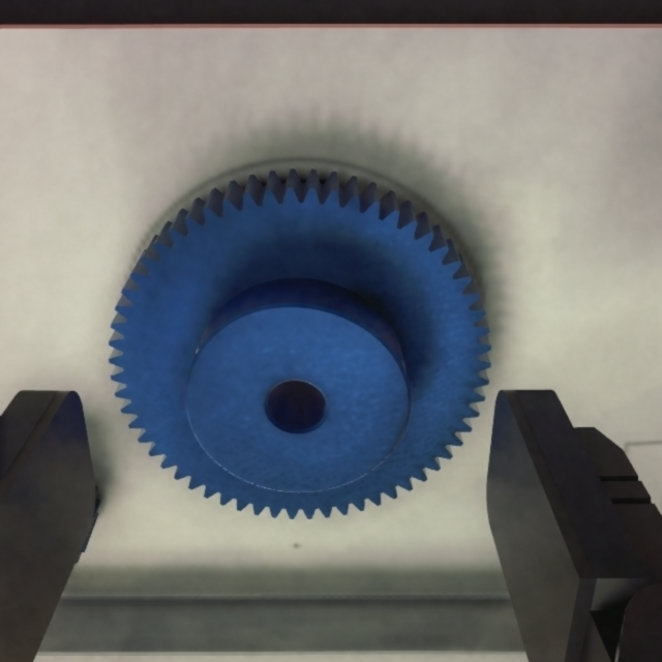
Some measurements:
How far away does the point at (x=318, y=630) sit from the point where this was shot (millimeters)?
157 mm.
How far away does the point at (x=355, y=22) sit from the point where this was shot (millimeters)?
121 mm.
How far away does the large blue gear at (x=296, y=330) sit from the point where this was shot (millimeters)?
114 mm.
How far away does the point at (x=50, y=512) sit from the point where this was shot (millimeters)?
96 mm.
